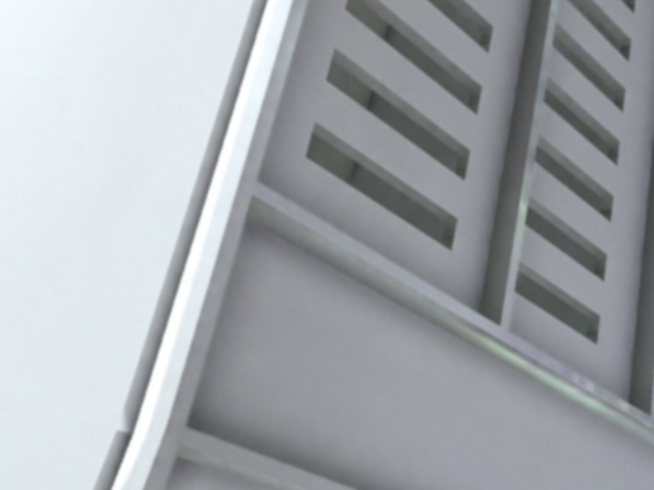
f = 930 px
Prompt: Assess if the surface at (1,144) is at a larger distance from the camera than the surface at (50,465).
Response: Yes

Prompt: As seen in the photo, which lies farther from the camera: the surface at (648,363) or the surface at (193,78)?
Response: The surface at (648,363)

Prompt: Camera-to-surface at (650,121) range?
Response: 31.0 cm

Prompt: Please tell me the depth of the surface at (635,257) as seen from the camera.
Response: 28.8 cm

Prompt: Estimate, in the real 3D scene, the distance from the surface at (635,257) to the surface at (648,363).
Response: 3.6 cm

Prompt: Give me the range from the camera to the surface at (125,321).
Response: 18.6 cm

